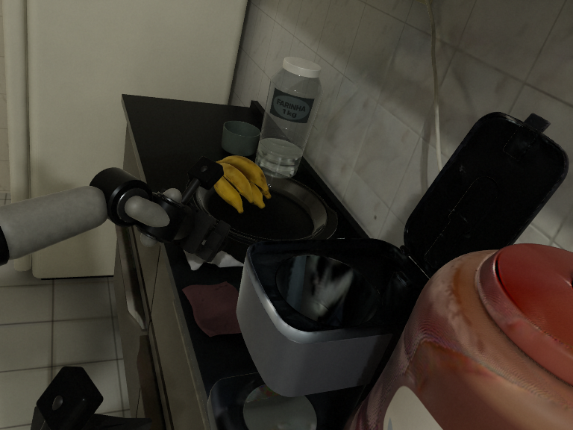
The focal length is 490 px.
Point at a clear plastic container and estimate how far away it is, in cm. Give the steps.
Location: (283, 145)
Edge pixels: (264, 113), (311, 129)
Apparent size = sqrt((311 - 264)^2 + (129 - 113)^2) = 50 px
Physical size: about 12.0 cm
Depth = focal length * physical size / apparent size = 490 * 12.0 / 50 = 117.6 cm
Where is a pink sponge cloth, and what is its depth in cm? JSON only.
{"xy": [207, 309], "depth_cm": 79.1}
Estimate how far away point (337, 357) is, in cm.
47.2
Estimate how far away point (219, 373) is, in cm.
69.7
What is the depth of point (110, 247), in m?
1.927
